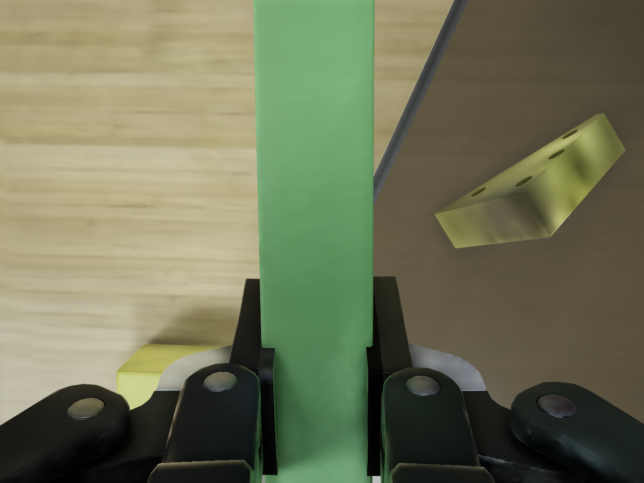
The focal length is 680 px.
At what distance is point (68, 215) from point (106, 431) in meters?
0.278

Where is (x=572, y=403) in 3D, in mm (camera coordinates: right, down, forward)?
(36, 23, 97)

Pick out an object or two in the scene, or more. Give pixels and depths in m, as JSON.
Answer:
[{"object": "yellow block", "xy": [532, 181], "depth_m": 0.259}]

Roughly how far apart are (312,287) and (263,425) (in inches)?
0.96

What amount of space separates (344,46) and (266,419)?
62 millimetres

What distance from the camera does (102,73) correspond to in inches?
13.27

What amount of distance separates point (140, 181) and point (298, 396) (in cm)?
24.8

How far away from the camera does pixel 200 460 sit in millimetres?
87

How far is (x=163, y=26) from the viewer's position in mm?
331

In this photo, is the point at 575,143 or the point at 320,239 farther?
the point at 575,143

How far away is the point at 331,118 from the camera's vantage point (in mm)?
111

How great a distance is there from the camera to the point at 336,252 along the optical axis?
0.115m

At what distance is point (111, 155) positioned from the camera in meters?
0.343

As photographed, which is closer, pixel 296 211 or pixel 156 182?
pixel 296 211

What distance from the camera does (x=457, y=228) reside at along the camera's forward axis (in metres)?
0.318

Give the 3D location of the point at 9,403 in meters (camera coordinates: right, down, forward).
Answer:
(-0.168, 0.087, 0.367)

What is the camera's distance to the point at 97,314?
0.356 m

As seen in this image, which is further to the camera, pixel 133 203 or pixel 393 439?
pixel 133 203
